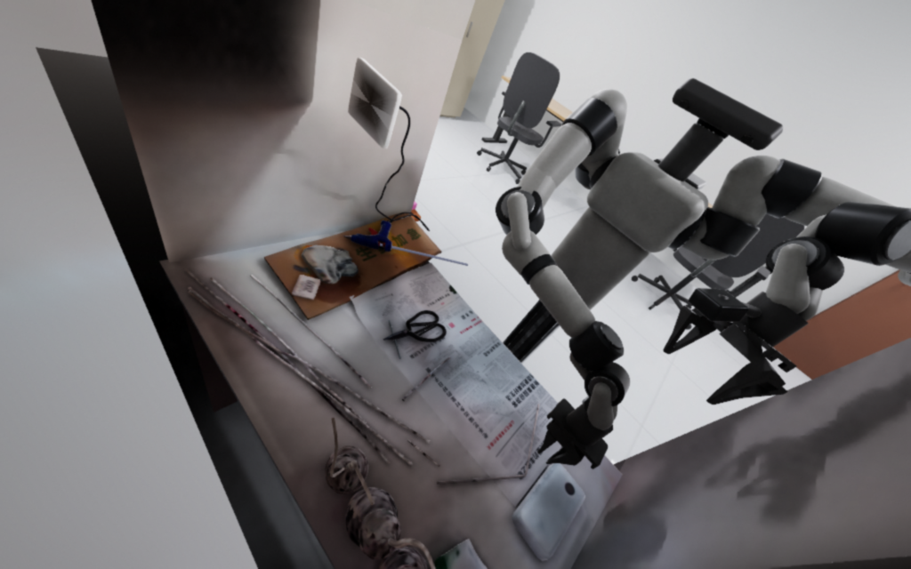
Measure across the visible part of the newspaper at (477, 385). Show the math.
True span ~ 53.9 cm
Endpoints: (389, 280), (546, 466)
Apparent span = sqrt((546 - 389)**2 + (466 - 280)**2) = 243 px
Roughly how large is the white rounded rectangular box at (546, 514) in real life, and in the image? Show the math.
True span ~ 14.7 cm
Endpoints: (526, 542), (573, 480)
Apparent span = sqrt((573 - 526)**2 + (542 - 480)**2) = 78 px
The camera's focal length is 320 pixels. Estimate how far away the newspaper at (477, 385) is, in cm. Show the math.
Depth = focal length * true span / apparent span = 320 * 53.9 / 243 = 71.0 cm
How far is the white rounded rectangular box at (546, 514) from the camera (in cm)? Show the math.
Depth = focal length * true span / apparent span = 320 * 14.7 / 78 = 60.3 cm
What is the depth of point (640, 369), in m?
2.189
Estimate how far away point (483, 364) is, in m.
0.759
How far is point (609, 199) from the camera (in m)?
0.675
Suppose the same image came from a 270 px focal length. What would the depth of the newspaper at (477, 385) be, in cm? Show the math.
Depth = focal length * true span / apparent span = 270 * 53.9 / 243 = 59.9 cm
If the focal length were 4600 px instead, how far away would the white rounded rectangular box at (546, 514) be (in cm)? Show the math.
Depth = focal length * true span / apparent span = 4600 * 14.7 / 78 = 866.9 cm
